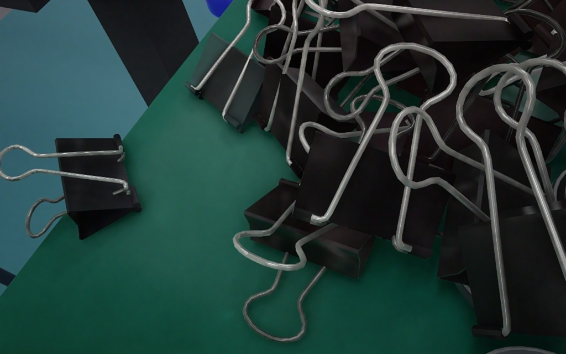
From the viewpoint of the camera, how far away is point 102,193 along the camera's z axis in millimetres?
195

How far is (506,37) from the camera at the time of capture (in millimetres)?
138

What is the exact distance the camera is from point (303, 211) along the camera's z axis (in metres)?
0.143

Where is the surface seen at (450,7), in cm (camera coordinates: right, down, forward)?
(4.8, -4.8, 14.8)

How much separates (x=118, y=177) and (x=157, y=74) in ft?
0.925

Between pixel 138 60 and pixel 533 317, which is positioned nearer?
pixel 533 317

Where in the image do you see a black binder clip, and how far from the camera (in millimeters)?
[519, 258], 114 millimeters

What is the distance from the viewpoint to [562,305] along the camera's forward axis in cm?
10.6

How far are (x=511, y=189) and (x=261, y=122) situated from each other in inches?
3.82

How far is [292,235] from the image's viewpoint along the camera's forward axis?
0.163 m

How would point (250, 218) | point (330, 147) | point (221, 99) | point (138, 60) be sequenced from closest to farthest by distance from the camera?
point (330, 147) < point (250, 218) < point (221, 99) < point (138, 60)

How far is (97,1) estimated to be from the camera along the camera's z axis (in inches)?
16.48

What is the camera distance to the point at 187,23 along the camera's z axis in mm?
463

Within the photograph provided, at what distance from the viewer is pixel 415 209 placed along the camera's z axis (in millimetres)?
143

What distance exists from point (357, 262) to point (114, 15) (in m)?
0.349

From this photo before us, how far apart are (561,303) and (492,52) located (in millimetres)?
70

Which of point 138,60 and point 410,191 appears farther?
point 138,60

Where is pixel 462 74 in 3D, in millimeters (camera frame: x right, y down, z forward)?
(50, -28, 144)
